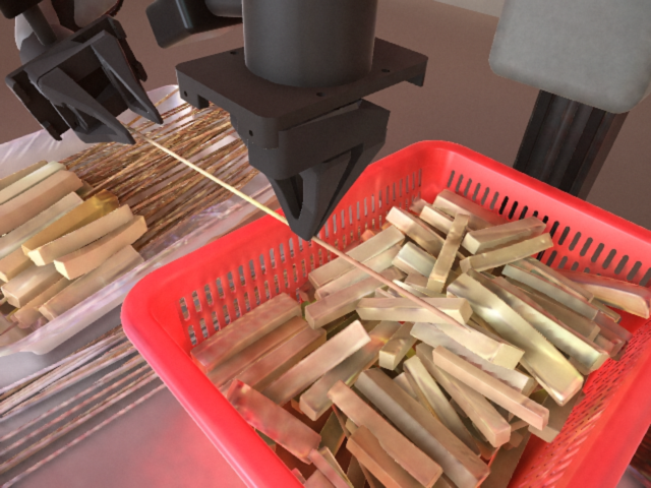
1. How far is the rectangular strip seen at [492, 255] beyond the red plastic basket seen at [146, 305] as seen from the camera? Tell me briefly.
Roughly 7.8 centimetres.
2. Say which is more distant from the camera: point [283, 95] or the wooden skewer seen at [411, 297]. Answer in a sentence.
I'd go with the wooden skewer seen at [411, 297].
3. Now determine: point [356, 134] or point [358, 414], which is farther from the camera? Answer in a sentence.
That's point [358, 414].
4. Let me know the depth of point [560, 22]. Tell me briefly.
Looks like 49.0 centimetres.
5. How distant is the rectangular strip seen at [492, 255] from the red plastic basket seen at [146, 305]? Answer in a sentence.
That's roughly 25.7 centimetres.
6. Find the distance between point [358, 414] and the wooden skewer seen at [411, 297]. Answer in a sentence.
The distance is about 10.0 centimetres.
